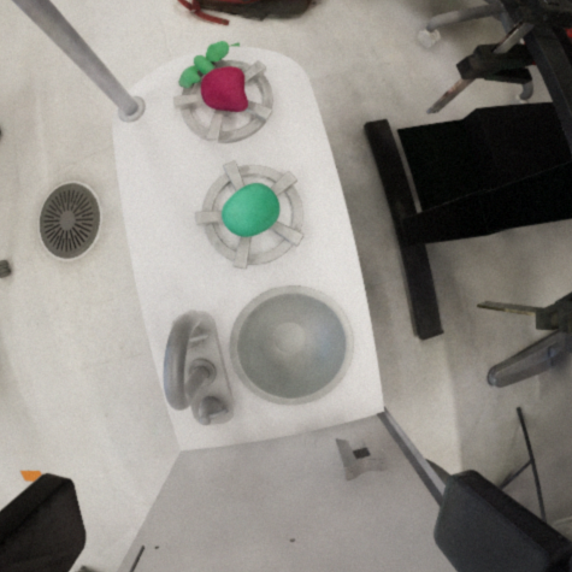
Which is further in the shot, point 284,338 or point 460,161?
point 460,161

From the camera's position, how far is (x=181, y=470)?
0.40m

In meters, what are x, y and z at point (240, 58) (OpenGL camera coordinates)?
(-0.061, 0.333, -0.426)

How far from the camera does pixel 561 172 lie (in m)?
0.30

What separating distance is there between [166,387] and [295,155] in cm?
32.8

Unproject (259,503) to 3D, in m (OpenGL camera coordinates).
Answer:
(-0.022, -0.230, -0.314)

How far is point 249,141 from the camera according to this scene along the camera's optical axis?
17.14 inches

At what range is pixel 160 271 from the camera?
441mm

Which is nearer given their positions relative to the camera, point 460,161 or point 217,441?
point 217,441

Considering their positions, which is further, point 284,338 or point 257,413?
point 284,338

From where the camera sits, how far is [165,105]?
426 mm

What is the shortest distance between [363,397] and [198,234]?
0.32m

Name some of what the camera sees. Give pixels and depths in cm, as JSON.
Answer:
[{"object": "green toy", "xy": [252, 205], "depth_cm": 36.5}, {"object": "toy sink bowl", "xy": [267, 341], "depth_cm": 50.9}, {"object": "pink plush beet", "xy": [218, 95], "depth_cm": 37.7}]

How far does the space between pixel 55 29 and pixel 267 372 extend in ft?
1.64

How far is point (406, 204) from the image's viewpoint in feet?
2.83

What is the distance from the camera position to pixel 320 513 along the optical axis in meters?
0.28

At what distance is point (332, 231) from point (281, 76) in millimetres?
237

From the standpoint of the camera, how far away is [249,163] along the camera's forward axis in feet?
1.44
